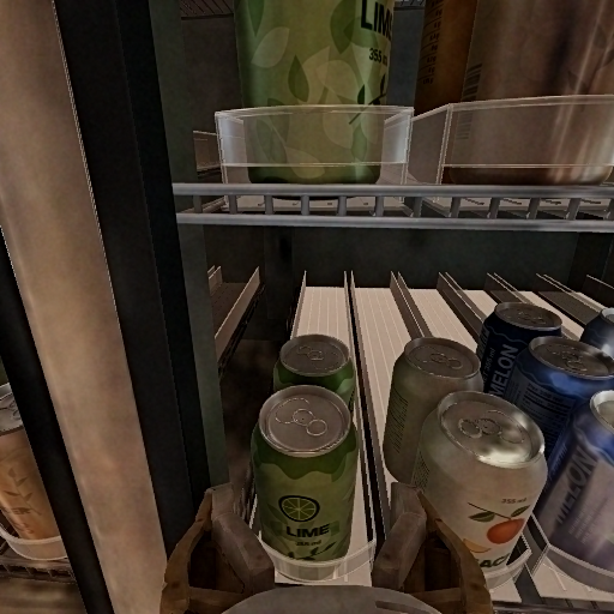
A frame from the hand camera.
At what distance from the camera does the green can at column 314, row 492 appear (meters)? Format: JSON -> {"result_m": 0.17}
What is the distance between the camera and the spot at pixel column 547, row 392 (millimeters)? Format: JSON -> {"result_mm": 231}
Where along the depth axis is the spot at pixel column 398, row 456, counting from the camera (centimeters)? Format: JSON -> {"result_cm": 26}
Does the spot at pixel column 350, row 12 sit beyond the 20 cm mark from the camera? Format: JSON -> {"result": false}
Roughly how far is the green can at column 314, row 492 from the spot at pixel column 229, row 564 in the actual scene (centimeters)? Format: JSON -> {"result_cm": 7}
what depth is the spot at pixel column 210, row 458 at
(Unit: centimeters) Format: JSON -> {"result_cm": 21}
